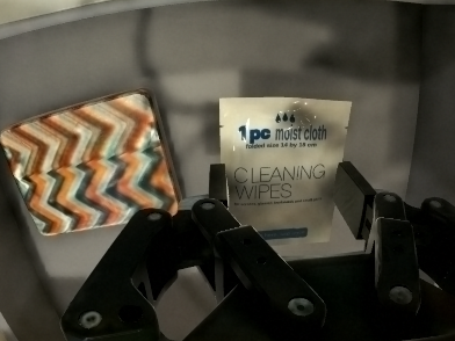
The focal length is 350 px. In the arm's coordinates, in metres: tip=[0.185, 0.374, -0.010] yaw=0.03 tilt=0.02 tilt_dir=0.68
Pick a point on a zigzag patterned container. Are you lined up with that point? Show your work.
Zigzag patterned container: at (67, 173)
Spot straight below the gripper: (265, 143)
Gap right in the image ≈ -0.123 m
Gap up in the image ≈ -0.008 m
Image right, in the arm's axes = (cos(yaw), sin(yaw)) = (cos(0.03), sin(0.03)) = (1.000, 0.030)
Image up, in the arm's axes = (-sin(yaw), cos(yaw)) = (-0.030, 1.000)
Move = gap right · image right + gap up · image up = -0.123 · (1.000, 0.030) + (-0.008) · (-0.030, 1.000) = (-0.123, -0.012) m
Target = tip + move = (0.185, 0.374) + (-0.123, -0.012) = (0.062, 0.362) m
Length of the move = √((-0.123)² + (-0.012)²) = 0.124 m
Lined up (within 0.02 m)? 0.124 ≥ 0.02, so no
